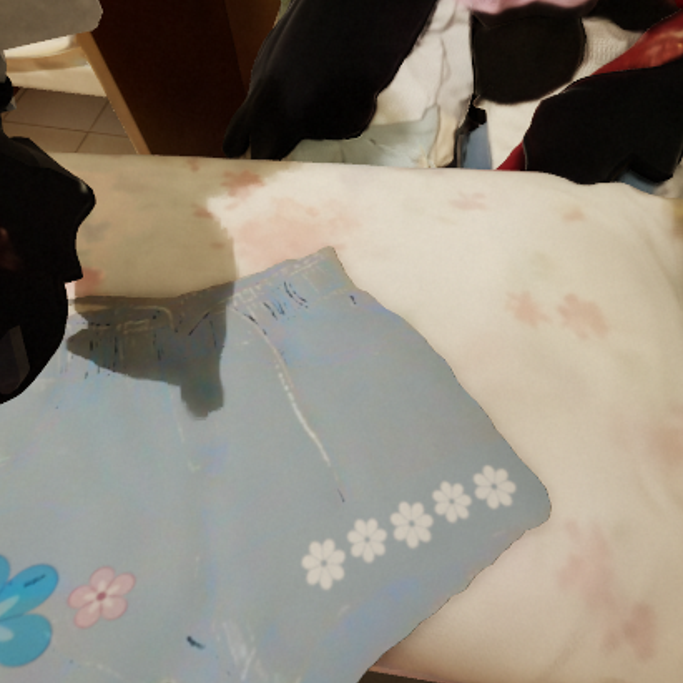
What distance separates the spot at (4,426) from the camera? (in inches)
about 14.1 in
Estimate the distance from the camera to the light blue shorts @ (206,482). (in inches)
about 13.5 in
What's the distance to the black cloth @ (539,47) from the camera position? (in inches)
about 19.7 in
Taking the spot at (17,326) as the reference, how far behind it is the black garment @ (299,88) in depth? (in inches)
about 11.6 in
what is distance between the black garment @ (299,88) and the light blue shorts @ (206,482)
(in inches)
about 17.4 in
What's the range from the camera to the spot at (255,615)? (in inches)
about 12.5 in
